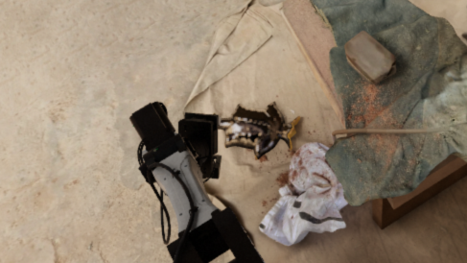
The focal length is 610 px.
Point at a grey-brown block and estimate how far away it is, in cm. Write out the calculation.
Pixel: (372, 55)
Opposite edges: (351, 38), (388, 76)
Size in pixels = sqrt((388 - 351)^2 + (76 - 38)^2) = 53 px
Physical size ≈ 8.9 cm
Depth = focal length * physical size / size in pixels = 610 * 8.9 / 53 = 102.4 cm
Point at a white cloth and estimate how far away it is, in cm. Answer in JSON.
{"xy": [321, 190], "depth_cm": 109.9}
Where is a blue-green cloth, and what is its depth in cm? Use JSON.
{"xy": [439, 57], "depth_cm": 98.2}
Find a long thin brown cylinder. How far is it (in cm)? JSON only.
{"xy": [387, 130], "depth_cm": 94.5}
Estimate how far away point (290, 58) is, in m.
1.422
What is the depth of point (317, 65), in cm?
110.8
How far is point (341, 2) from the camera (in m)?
1.138
